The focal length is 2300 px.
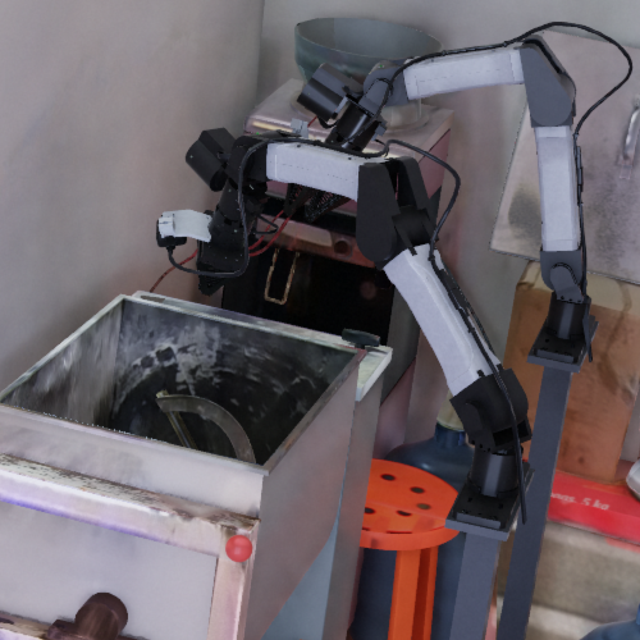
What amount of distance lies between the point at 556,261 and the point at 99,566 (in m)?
0.92

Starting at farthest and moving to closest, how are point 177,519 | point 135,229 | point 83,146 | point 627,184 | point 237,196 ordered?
1. point 627,184
2. point 135,229
3. point 83,146
4. point 237,196
5. point 177,519

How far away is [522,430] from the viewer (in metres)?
2.98

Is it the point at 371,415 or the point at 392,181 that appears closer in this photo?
the point at 392,181

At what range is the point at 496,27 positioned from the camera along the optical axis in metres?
4.00

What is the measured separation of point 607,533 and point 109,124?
1.08m

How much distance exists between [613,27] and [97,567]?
1499 mm

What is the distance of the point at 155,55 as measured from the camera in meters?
3.60

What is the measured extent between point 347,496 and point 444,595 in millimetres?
721

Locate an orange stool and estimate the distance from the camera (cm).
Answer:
[415, 499], 381.1 cm

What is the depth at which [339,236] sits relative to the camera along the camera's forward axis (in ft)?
12.82

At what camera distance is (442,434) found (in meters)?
4.07

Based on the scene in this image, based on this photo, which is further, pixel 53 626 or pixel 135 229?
pixel 135 229

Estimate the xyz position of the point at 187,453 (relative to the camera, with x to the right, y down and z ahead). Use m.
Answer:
(-0.165, 0.167, 2.871)

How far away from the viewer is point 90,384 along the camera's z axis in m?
3.29

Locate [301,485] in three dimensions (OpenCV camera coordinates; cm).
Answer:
(-2.5, 22.1, 308.1)

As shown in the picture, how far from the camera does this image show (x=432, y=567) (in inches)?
153.81

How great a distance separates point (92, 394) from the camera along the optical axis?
3317 millimetres
